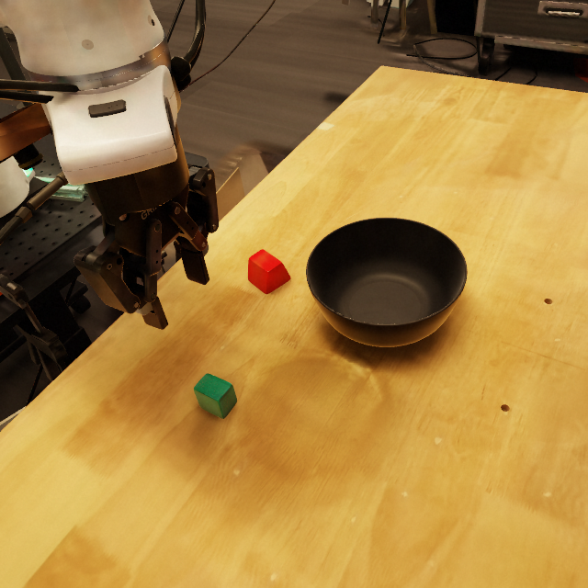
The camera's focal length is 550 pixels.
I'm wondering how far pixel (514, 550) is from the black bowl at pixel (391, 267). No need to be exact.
34 centimeters
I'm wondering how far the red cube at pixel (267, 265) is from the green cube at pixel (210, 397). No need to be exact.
19 centimeters
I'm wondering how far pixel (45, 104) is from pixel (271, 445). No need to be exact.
35 centimeters
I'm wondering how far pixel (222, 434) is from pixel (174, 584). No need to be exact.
14 centimeters
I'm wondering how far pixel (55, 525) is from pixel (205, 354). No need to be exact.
22 centimeters
